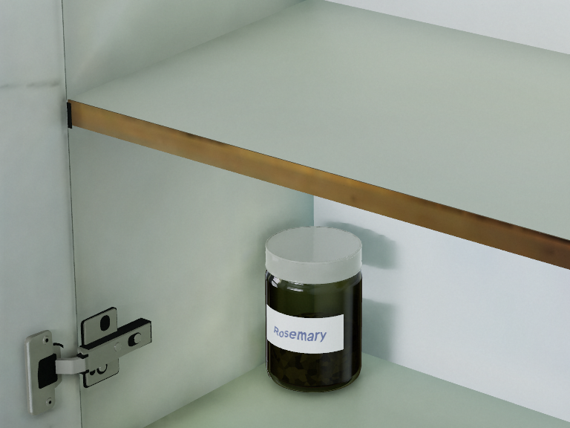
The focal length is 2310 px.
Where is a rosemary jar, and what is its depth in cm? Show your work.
Location: (317, 336)
Edge pixels: (265, 331), (362, 331)
Apparent size = 362 − 265 = 97 px
True size ≈ 7.6 cm
Depth = focal length × true size / apparent size = 2310 × 7.6 / 97 = 181.0 cm
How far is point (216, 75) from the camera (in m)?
1.670
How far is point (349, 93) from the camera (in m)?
1.623
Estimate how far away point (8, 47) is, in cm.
158.5
